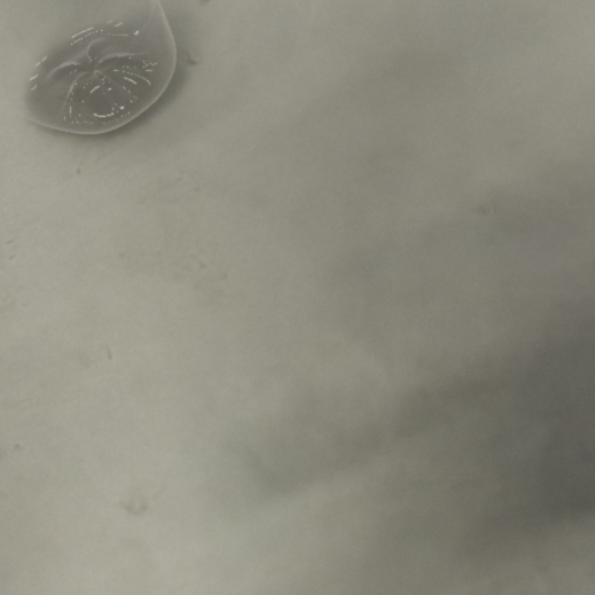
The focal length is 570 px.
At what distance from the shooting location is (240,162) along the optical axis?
0.19 meters

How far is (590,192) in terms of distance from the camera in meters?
0.18

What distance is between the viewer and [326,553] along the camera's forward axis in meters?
0.15

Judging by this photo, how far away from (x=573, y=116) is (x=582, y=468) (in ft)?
0.34

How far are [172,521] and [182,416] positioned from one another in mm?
29

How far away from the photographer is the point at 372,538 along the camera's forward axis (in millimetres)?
147

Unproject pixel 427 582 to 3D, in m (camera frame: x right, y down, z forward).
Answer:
(0.031, 0.070, 0.142)

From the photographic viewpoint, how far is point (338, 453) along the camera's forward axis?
155 millimetres

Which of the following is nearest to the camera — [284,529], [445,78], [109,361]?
[284,529]

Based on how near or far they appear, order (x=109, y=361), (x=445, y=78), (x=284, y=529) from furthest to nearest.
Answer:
1. (x=445, y=78)
2. (x=109, y=361)
3. (x=284, y=529)

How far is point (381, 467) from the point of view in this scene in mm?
153

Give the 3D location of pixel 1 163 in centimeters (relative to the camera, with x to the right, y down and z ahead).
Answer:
(-11.1, -5.0, 20.3)

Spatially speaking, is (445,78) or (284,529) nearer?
(284,529)

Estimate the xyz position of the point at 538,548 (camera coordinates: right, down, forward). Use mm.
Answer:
(57, 61, 144)

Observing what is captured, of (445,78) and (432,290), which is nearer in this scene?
(432,290)

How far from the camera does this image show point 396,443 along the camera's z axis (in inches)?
6.11

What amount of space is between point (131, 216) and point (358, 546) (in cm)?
12.3

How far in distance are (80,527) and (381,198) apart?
0.13m

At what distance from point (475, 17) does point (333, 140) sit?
0.214 ft

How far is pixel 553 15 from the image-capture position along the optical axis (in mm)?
204

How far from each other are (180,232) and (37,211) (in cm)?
5.5

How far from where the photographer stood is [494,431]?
15.5cm
